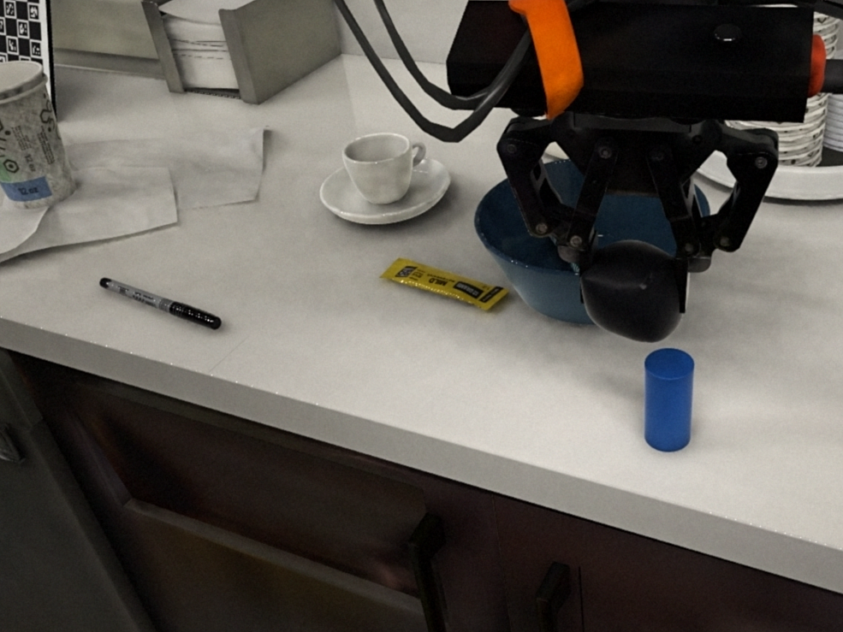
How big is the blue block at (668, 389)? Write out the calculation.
Actual size: about 6.7 cm
Opposite edges: (668, 452), (669, 348)
Size in pixels = sqrt((669 - 668)^2 + (452 - 348)^2) = 104 px
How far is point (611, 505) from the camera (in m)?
0.559
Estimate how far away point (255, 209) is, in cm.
86.1
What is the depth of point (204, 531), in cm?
84.8
